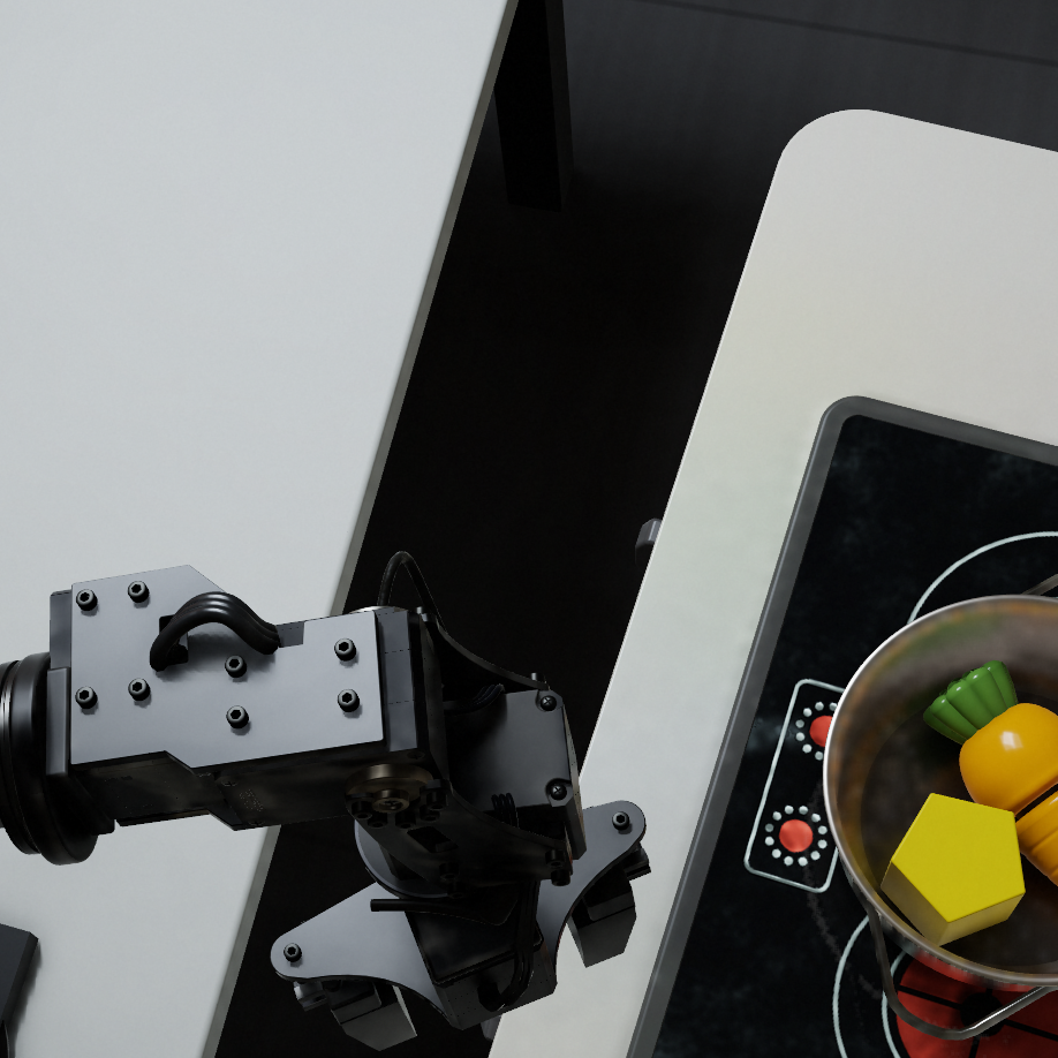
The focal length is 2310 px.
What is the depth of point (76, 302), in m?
1.000
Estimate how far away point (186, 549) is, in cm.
95.1
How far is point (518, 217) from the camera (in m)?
1.489
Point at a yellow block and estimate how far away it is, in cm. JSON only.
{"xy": [959, 870], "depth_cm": 70.3}
